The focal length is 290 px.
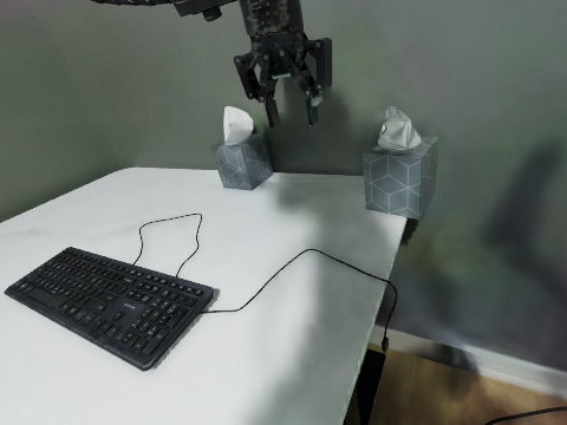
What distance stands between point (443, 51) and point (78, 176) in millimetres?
1320

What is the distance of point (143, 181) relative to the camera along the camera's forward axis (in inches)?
43.25

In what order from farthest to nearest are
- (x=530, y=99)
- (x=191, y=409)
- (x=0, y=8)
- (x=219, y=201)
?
(x=0, y=8)
(x=219, y=201)
(x=530, y=99)
(x=191, y=409)

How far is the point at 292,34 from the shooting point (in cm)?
35.7

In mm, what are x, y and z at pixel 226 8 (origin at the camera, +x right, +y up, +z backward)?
(-138, 504, -727)

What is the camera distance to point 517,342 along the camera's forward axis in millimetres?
798

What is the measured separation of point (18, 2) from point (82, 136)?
43.7 cm

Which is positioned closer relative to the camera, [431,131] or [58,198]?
[431,131]

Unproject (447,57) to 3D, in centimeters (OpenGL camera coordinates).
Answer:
(32.5, 30.7, -54.6)

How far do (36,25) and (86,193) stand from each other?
0.591 meters

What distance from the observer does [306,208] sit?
2.222 feet

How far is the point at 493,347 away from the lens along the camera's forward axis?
851 mm

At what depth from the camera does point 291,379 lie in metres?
0.337

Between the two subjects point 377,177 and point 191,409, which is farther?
point 377,177

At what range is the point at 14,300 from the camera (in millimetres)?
602

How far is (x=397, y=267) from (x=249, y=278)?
1.831 feet

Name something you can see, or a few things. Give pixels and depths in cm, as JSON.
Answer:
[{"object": "keyboard cable", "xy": [385, 350], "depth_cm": 50.7}, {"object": "tissue box", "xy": [386, 185], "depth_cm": 55.5}, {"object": "black keyboard", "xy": [128, 301], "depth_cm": 49.4}]

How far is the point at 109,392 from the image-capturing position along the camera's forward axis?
37.9 centimetres
